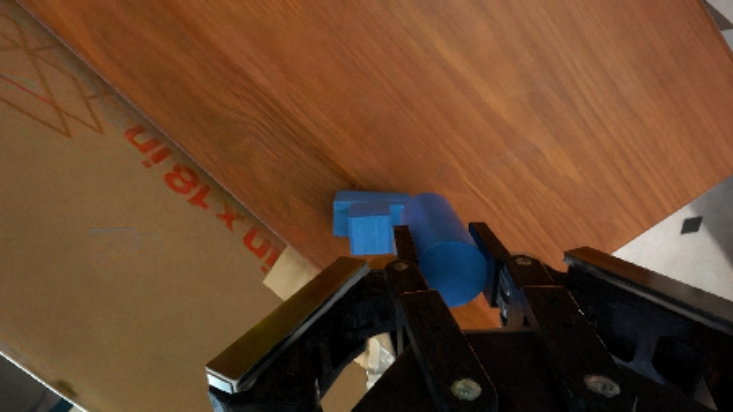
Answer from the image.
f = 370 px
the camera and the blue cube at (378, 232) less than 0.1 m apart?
nope

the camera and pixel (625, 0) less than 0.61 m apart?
yep

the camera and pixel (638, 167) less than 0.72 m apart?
yep

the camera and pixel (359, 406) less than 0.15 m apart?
yep

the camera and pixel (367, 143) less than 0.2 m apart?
nope

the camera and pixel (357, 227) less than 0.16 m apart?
nope

